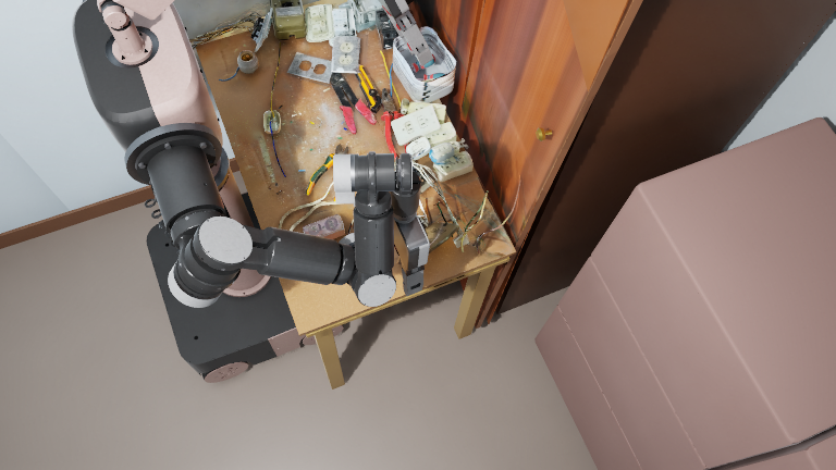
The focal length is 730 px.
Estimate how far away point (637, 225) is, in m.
1.47
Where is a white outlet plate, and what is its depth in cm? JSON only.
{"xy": [429, 122], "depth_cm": 180.7}
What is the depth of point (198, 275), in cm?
117.2
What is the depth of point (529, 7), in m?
1.35
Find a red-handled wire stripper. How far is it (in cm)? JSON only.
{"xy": [337, 79], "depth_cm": 189.0}
